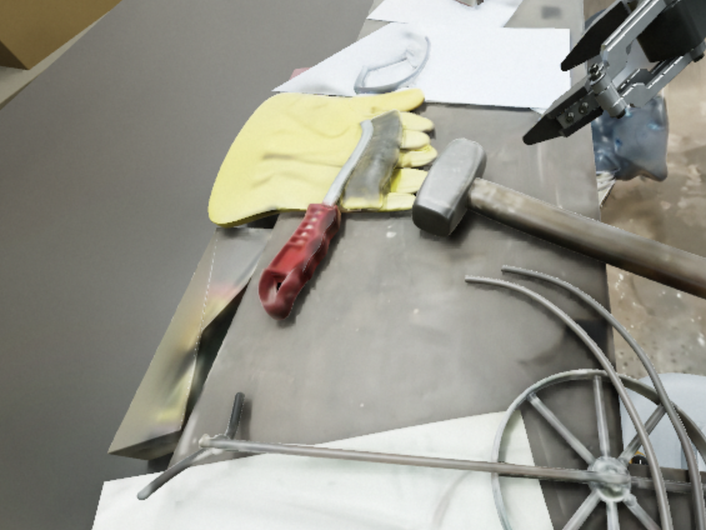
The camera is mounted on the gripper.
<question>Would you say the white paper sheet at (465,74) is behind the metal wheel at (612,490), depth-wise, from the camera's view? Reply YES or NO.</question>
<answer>YES</answer>
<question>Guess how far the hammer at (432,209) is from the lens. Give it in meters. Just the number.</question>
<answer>0.330</answer>
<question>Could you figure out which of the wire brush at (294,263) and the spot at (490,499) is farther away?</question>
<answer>wire brush at (294,263)</answer>
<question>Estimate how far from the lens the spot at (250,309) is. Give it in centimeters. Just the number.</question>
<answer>36.2</answer>
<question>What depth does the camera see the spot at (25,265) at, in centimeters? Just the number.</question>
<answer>52.0</answer>
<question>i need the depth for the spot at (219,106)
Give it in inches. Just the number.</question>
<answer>25.2</answer>
